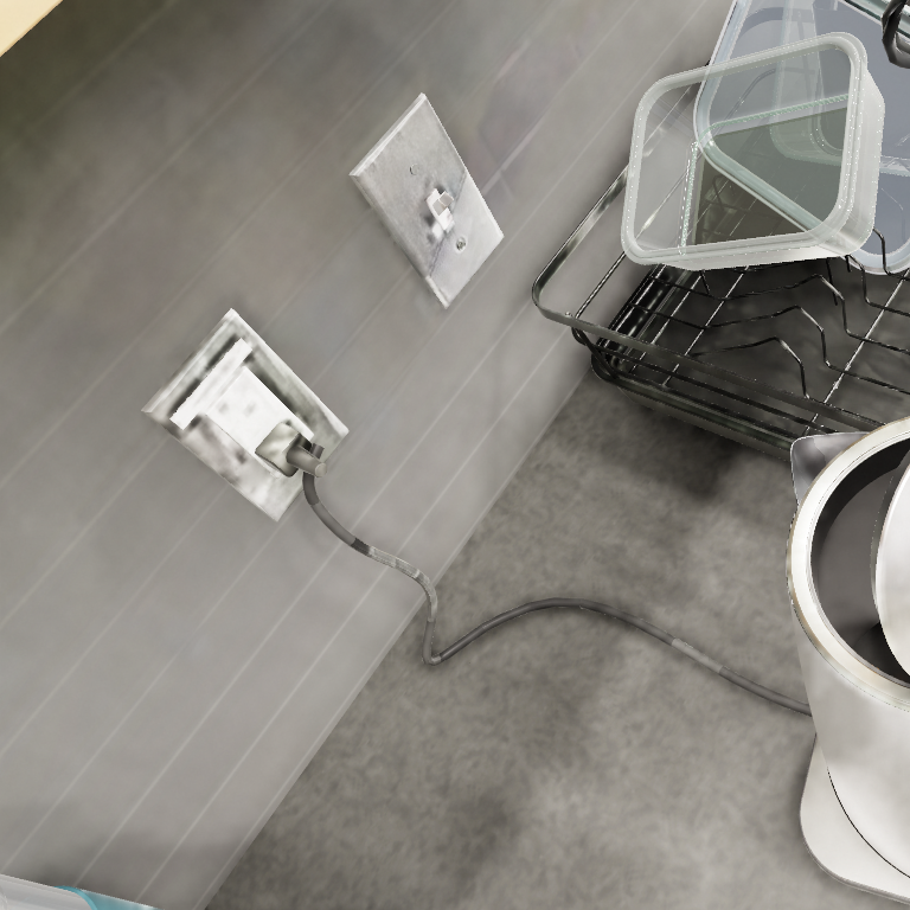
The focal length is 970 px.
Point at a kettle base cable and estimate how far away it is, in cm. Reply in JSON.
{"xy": [411, 571], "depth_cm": 60.1}
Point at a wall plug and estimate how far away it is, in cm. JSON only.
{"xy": [281, 442], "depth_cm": 52.2}
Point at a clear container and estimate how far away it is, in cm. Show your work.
Position in the image: (743, 200)
Endpoints: (629, 165), (881, 139)
Size in pixels = sqrt((881 - 629)^2 + (165 - 139)^2) = 253 px
Physical size: about 16.7 cm
Depth = focal length * physical size / size in pixels = 970 * 16.7 / 253 = 64.0 cm
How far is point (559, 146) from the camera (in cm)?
64.9
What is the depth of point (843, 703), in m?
0.344
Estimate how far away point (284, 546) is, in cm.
57.4
